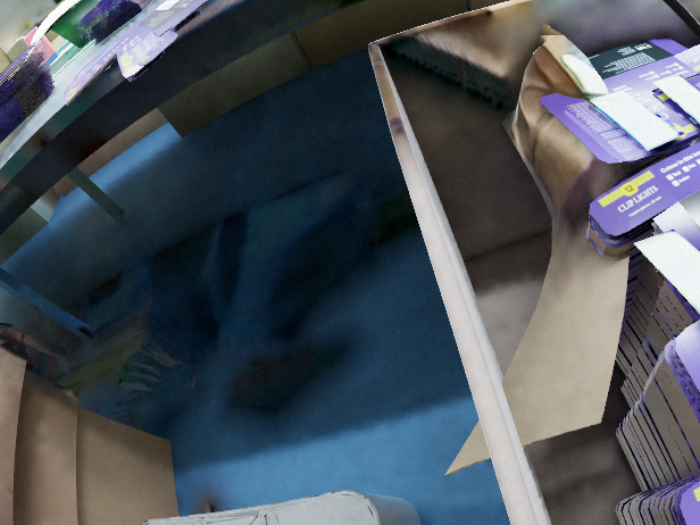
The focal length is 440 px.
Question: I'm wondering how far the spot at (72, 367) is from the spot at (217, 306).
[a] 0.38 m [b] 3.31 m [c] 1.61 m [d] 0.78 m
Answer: d

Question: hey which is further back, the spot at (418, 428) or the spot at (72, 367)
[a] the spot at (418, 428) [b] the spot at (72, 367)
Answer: b

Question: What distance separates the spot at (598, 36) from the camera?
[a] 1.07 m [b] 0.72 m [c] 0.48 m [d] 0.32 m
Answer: d

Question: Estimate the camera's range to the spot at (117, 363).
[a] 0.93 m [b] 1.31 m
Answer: b

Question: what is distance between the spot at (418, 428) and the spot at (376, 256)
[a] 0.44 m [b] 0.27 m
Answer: a

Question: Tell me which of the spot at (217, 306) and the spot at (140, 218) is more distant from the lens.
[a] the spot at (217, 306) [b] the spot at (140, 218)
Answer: b

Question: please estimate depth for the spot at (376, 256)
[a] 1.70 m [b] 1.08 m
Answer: b

